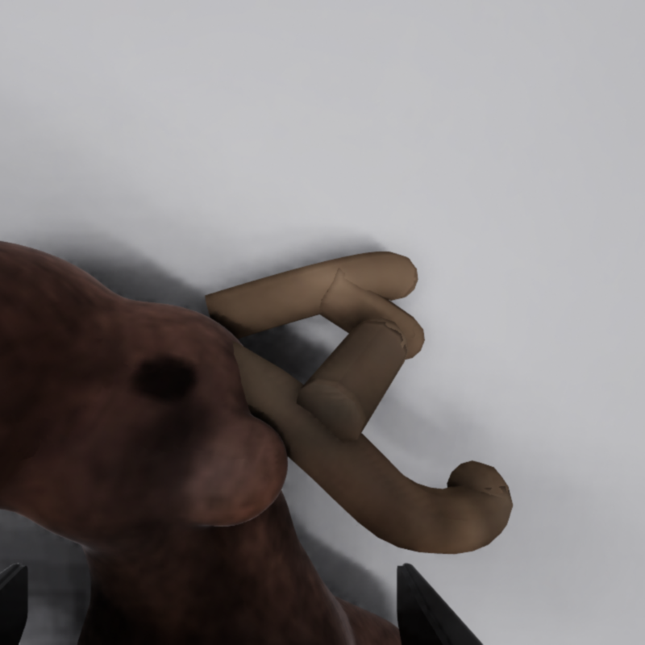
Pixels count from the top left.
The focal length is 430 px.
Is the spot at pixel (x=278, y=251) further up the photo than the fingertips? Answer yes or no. Yes.
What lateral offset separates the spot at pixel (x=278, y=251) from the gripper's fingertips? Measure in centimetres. Right by 1.4 cm.
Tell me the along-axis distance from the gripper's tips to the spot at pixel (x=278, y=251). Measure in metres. 0.032 m.
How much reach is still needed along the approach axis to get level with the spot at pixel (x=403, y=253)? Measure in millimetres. 38 mm.
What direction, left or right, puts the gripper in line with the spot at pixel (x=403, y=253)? Right.
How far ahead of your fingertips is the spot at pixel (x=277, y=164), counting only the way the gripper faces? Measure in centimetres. 2.8 cm.
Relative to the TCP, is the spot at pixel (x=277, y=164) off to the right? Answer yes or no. Yes.
